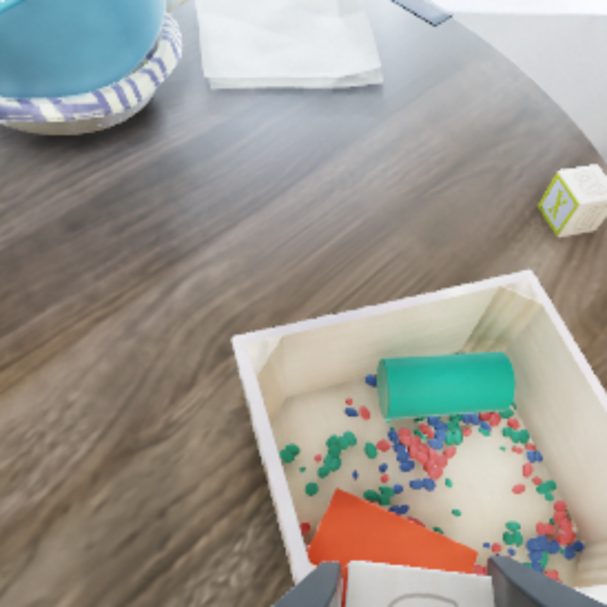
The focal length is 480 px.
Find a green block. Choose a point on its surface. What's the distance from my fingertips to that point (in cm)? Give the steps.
Where the fingertips would meet: at (408, 584), depth ~ 10.3 cm
Green block: at (413, 384), depth ~ 21.4 cm
Forward = object depth - fingertip depth = 21.4 - 10.3 = 11.1 cm
Right of the fingertips ~ 1.3 cm
Down from the fingertips ~ -4.1 cm
Distance = sqrt(forward**2 + right**2 + down**2) = sqrt(11.1**2 + 1.3**2 + (-4.1)**2) = 11.9 cm
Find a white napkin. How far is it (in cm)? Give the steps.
Pixel: (266, 52)
Edges: (199, 27), (369, 27)
Size in the image = 369 - 199 = 170 px
True size ~ 12.6 cm
Depth = focal length * true size / size in the image = 480 * 12.6 / 170 = 35.6 cm
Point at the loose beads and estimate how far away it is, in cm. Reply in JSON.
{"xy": [457, 437], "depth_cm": 23.1}
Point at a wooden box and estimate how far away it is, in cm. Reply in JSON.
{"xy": [601, 495], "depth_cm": 20.0}
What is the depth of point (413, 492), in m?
0.220
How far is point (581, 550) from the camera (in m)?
0.215
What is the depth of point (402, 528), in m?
0.184
